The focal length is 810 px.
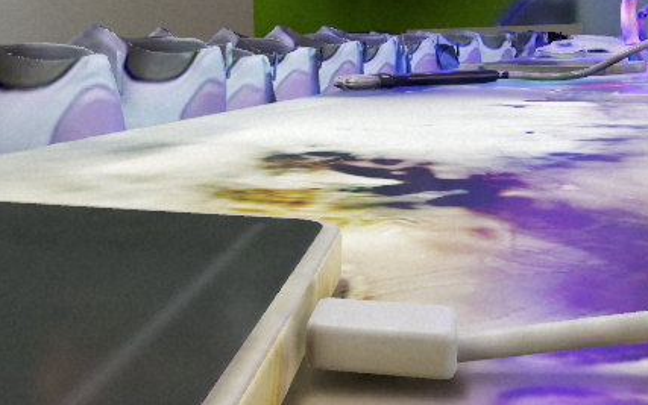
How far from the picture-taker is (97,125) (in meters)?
0.465

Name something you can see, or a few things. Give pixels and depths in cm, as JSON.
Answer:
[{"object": "black brush", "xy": [358, 79], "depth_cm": 57.6}]

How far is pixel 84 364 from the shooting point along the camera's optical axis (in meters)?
0.072

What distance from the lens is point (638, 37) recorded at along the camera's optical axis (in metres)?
0.922

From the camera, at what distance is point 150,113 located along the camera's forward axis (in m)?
0.562

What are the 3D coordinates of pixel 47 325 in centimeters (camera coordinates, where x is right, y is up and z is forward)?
(-2.7, -1.2, 8.1)

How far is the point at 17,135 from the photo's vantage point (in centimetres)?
45.2

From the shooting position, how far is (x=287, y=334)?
0.276 feet

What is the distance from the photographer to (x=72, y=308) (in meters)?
0.086

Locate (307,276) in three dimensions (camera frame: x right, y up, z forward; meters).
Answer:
(-0.002, -0.009, 0.100)

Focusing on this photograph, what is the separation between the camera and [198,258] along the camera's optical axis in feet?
0.347
